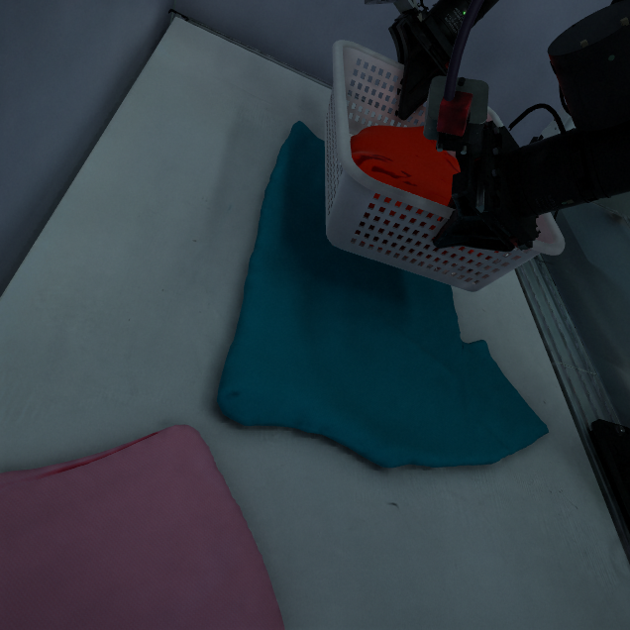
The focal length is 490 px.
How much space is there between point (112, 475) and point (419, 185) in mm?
431

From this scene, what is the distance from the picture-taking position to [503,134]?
1.283 feet

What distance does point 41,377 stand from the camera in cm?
40.3

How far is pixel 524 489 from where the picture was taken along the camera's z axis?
21.88 inches

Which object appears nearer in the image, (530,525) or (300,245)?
(530,525)

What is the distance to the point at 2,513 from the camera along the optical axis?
30.7cm

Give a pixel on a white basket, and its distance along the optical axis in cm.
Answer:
(343,198), 47.6 cm

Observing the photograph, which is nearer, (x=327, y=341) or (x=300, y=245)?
(x=327, y=341)

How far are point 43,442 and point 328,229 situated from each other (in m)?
0.328

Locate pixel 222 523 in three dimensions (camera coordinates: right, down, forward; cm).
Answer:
(-6.6, 14.9, 34.7)

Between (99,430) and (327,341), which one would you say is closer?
(99,430)

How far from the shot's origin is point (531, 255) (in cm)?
50.7

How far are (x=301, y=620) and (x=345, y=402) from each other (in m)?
0.200

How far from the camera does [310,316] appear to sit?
575 mm

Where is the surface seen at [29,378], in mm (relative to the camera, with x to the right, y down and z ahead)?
(-234, 52, 398)

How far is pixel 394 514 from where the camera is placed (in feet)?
1.522

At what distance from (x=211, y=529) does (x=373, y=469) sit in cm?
19.6

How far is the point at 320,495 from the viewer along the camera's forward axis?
0.443 m
